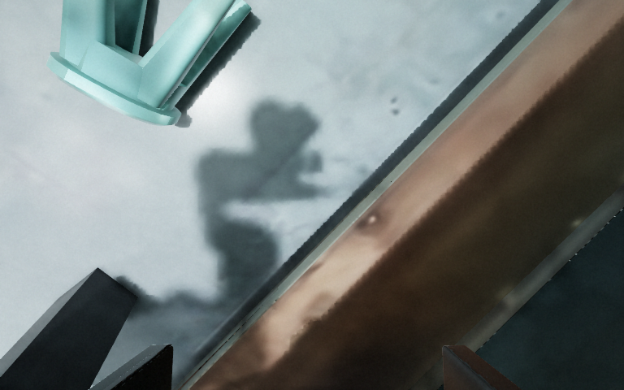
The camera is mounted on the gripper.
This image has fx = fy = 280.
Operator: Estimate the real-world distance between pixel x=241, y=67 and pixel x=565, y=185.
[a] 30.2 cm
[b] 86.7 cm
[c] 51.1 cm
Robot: b
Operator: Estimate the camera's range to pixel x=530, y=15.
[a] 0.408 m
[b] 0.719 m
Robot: b
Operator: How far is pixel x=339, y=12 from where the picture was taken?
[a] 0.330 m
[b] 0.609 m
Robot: b
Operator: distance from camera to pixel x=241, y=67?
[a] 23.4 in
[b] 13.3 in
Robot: a
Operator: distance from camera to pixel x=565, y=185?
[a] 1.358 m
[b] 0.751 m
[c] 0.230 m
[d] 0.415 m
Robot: b
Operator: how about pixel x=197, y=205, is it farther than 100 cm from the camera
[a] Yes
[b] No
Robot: b
